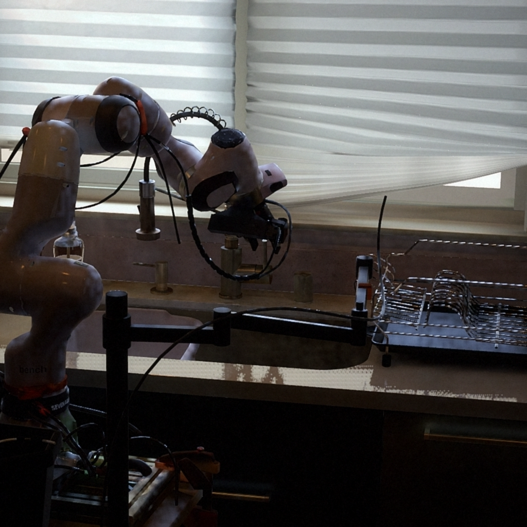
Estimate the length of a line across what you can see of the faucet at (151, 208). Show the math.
Actual size ≈ 13.1 cm
Opposite edges: (149, 241), (154, 180)
Size in the image = √((154 - 149)² + (241 - 180)²) = 61 px
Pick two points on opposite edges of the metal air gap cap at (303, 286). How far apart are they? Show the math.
Actual size ≈ 7.5 cm
Opposite edges: (303, 270), (303, 304)
Size in the image = 304 - 270 = 34 px
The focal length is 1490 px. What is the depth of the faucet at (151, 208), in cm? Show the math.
Distance from the camera = focal length × actual size / size in the image = 1490 × 13.1 / 61 = 320.0 cm
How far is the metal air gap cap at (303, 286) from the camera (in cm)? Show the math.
Distance from the camera = focal length × actual size / size in the image = 1490 × 7.5 / 34 = 328.7 cm
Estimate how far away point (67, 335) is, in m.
2.679
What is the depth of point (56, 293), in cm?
261.9
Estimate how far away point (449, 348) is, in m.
2.916
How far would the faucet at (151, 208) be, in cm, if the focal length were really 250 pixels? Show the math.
Distance from the camera = focal length × actual size / size in the image = 250 × 13.1 / 61 = 53.7 cm
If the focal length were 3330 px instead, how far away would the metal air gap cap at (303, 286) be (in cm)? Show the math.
Distance from the camera = focal length × actual size / size in the image = 3330 × 7.5 / 34 = 734.6 cm
